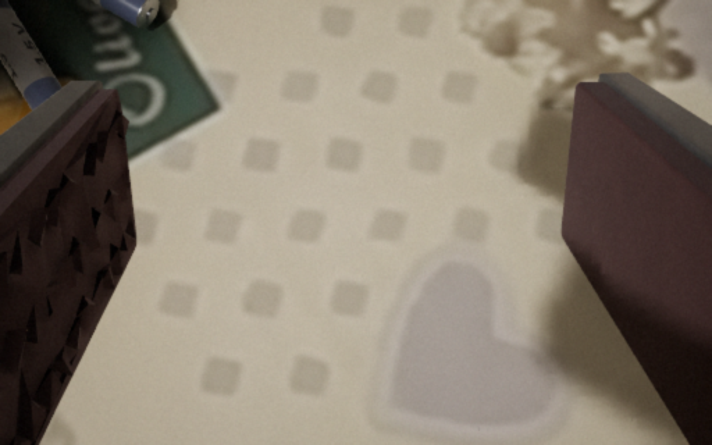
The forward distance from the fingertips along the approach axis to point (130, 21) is 149 millimetres.
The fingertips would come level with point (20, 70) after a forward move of 135 millimetres.
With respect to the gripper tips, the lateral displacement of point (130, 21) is 59 millimetres to the left.
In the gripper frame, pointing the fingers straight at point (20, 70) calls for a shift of 87 millimetres to the left and 20 millimetres down.
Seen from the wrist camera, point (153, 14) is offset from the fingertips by 53 millimetres to the left.
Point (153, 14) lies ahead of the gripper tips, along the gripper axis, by 150 millimetres.
